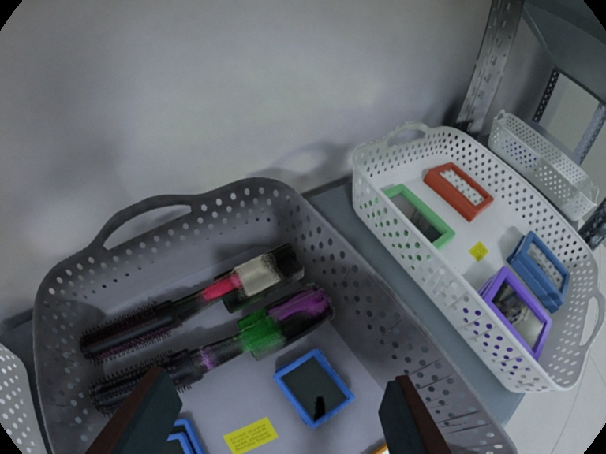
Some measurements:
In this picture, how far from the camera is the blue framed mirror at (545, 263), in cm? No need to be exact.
It's roughly 22 cm from the lens.
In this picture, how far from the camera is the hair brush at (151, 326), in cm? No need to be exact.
It's roughly 17 cm from the lens.
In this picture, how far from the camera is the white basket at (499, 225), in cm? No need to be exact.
It's roughly 30 cm from the lens.
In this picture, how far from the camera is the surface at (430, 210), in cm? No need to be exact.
It's roughly 27 cm from the lens.
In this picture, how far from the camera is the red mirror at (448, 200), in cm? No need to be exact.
It's roughly 32 cm from the lens.
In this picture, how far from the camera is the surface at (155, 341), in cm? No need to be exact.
It's roughly 18 cm from the lens.
